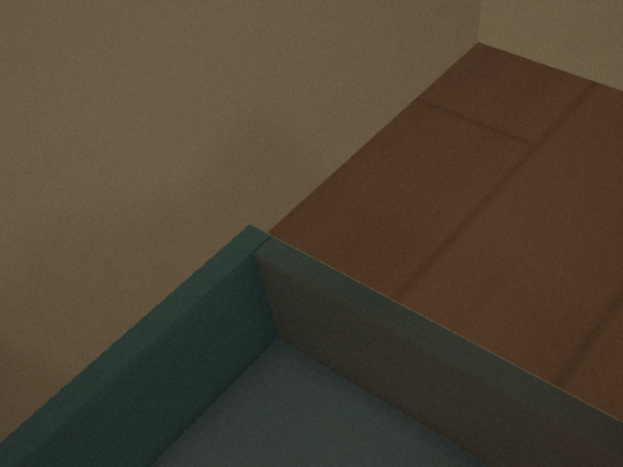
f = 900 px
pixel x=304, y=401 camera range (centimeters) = 28.5
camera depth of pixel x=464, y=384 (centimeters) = 24.0
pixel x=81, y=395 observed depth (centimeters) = 23.8
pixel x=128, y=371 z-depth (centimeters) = 24.5
